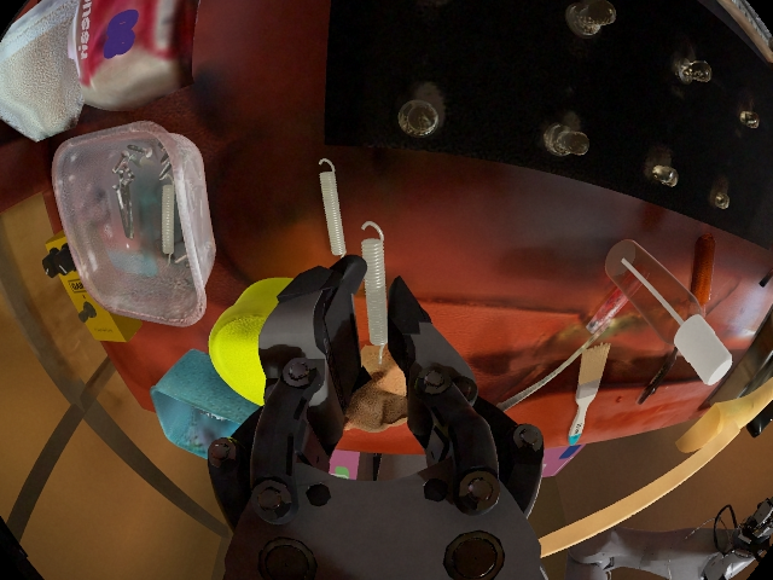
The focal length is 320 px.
<question>Give me the fingertip distance to the flat paintbrush. Give it in millimeters. Leave out the unit.</question>
<answer>247</answer>
<question>The clear tub at (147, 279), left of the hand or right of it?</question>
<answer>left</answer>
<question>Would moving the gripper 29 mm in its pointing direction leave it still before the clear tub at (147, 279)? Write 1 for yes and 0 for no.</question>
<answer>1</answer>
